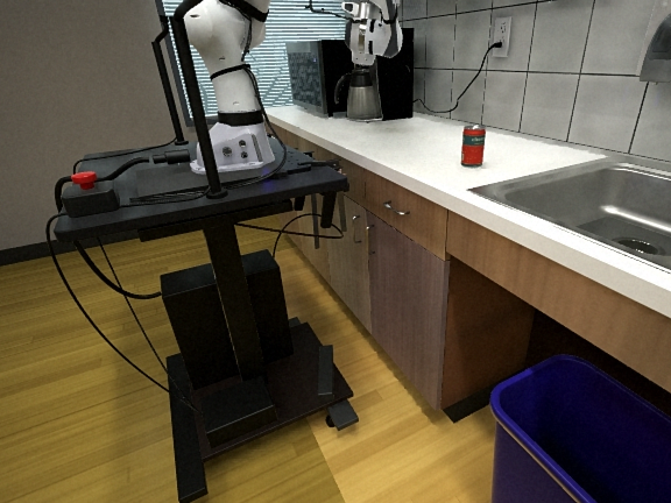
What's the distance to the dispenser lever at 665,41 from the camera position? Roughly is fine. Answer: The camera is 0.8 m from the dispenser lever at 665,41.
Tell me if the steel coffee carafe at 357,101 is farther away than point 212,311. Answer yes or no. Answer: Yes.
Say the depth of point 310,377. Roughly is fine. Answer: Somewhere near 1.4 m.
